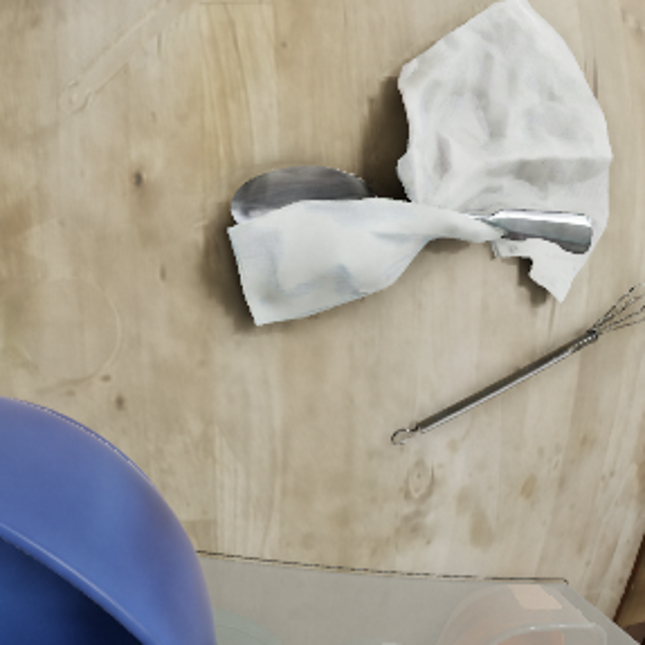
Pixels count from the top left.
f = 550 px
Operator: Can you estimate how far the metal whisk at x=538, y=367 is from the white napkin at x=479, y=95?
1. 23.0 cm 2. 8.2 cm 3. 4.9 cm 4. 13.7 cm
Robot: 4. 13.7 cm
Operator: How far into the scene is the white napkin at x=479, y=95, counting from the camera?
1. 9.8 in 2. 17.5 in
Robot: 1. 9.8 in
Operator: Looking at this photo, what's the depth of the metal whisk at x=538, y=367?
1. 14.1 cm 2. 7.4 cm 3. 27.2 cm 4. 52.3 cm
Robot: 3. 27.2 cm
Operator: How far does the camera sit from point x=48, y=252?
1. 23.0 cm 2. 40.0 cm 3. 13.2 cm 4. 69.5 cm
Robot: 1. 23.0 cm
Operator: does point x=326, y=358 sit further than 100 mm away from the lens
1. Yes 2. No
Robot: 1. Yes
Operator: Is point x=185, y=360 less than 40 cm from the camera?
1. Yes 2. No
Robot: 1. Yes
